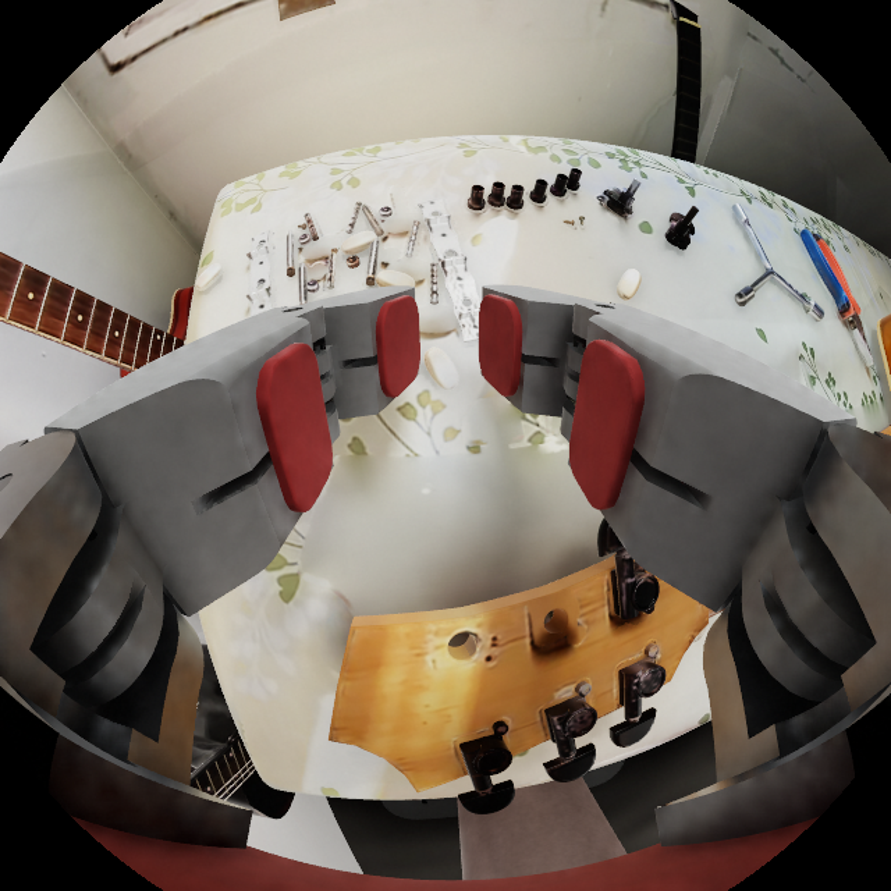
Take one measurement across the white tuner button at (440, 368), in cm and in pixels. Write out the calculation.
Real size ≈ 2.1 cm
Endpoints: (429, 349), (453, 388)
Size in pixels = √((453 − 429)² + (388 − 349)²) = 46 px
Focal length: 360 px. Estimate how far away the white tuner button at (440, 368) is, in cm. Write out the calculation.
Depth = focal length × real size ÷ size in pixels = 360 × 2.1 ÷ 46 = 16.4 cm
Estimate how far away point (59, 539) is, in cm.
1.9
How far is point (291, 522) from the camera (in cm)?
6.5
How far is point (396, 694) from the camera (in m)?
0.105
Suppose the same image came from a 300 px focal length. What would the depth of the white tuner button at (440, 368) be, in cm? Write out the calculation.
Depth = focal length × real size ÷ size in pixels = 300 × 2.1 ÷ 46 = 13.7 cm
